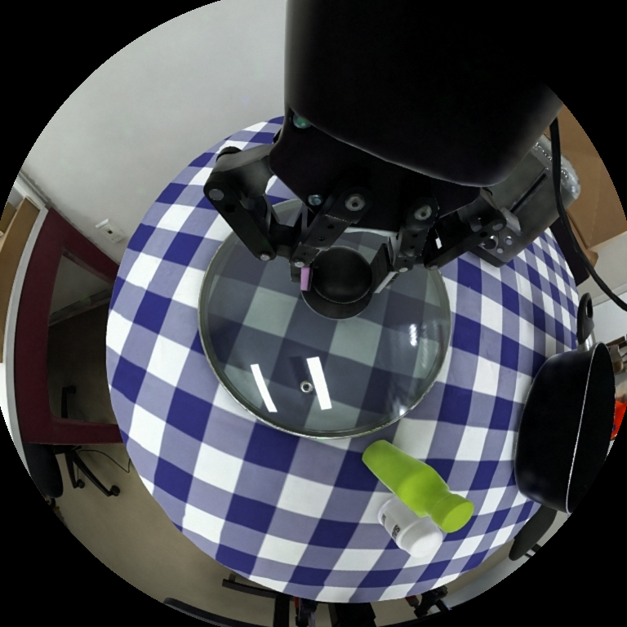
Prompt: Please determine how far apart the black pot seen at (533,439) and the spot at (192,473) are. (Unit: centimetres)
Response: Approx. 38.4 cm

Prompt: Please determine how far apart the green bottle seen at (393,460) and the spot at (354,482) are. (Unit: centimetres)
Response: Approx. 6.7 cm

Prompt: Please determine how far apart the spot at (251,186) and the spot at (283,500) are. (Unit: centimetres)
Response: Approx. 24.0 cm

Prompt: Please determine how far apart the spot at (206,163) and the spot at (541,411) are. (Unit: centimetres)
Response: Approx. 57.8 cm

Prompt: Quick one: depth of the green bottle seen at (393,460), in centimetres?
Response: Approx. 13.3 cm

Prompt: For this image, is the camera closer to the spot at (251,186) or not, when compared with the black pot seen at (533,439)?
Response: Yes

